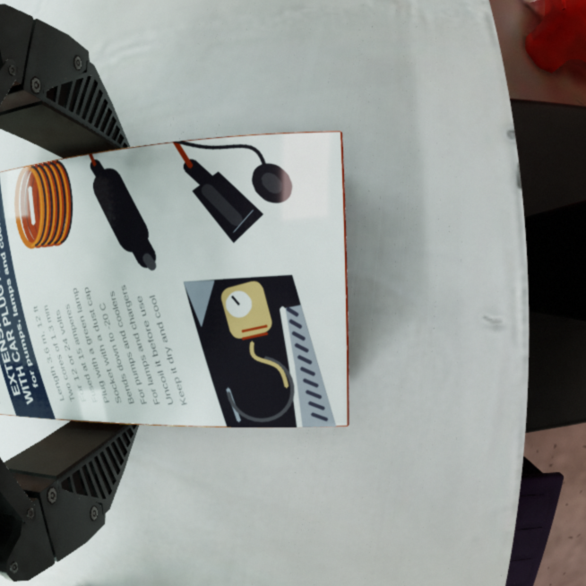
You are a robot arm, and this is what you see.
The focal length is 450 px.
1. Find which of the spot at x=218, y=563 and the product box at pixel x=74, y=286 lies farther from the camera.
spot at x=218, y=563
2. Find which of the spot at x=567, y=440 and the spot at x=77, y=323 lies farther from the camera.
spot at x=567, y=440
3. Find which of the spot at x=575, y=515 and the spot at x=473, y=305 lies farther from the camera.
spot at x=575, y=515
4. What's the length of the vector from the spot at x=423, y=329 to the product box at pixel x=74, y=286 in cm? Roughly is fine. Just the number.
15
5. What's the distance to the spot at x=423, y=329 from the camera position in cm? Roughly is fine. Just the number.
19
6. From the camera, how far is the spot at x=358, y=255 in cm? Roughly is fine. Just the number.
19
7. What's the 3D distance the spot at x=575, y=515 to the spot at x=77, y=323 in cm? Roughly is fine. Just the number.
133
